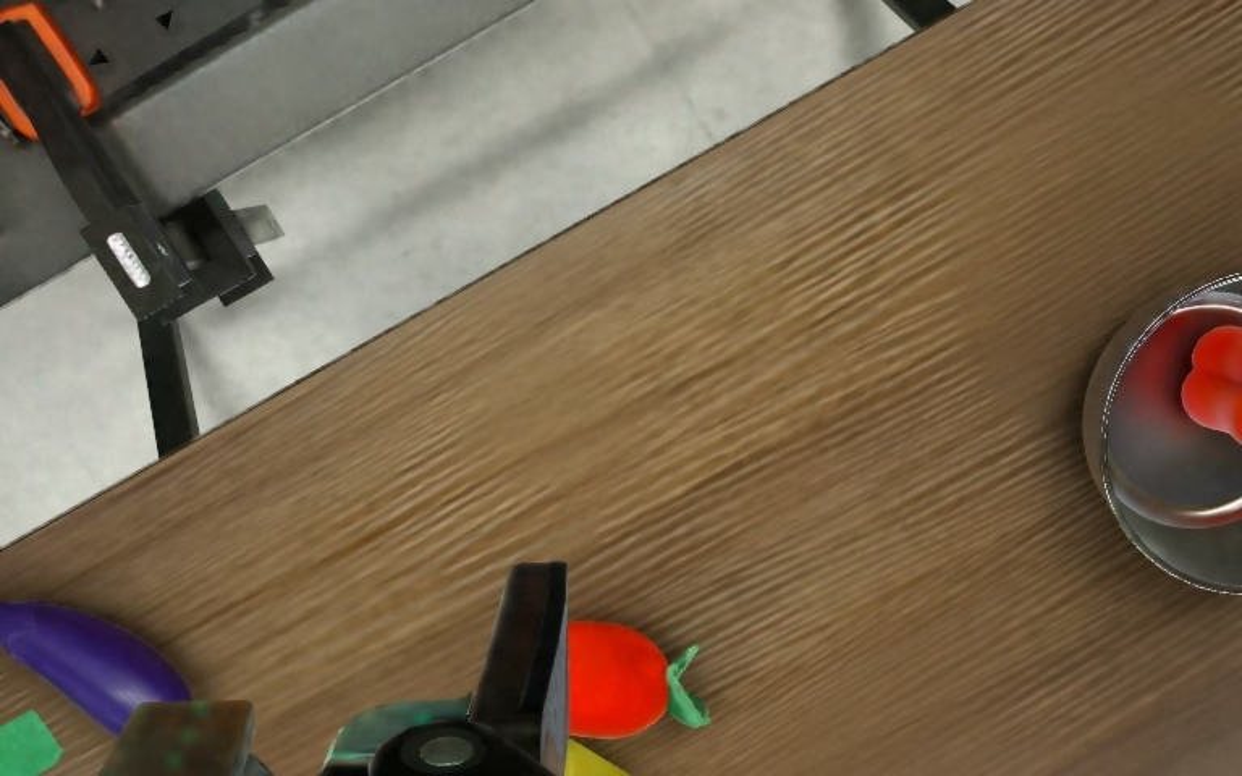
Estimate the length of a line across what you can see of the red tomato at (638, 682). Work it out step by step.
Physical span ~ 3.6 cm
Edge pixels: (638, 632), (639, 732)
Span in the image = sqrt((639 - 638)**2 + (732 - 632)**2) = 100 px
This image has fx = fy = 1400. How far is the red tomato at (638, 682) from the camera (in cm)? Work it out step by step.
Depth = focal length * physical span / span in the image = 1400 * 3.6 / 100 = 50.4 cm
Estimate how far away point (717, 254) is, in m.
0.52
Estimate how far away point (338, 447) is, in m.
0.52
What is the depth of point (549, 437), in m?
0.53
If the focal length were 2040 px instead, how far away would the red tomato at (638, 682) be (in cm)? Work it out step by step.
Depth = focal length * physical span / span in the image = 2040 * 3.6 / 100 = 73.4 cm
